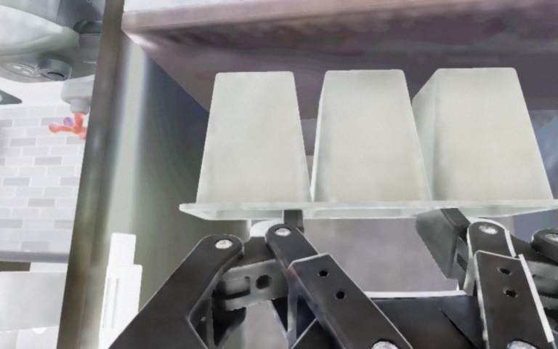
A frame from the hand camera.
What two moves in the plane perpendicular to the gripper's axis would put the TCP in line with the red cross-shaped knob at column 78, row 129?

Left: 26.9 cm; down: 4.0 cm.

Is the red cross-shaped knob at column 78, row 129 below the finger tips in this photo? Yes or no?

No.

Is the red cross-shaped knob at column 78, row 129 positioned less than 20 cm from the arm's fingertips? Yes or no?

No.

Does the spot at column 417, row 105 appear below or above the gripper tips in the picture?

Above.

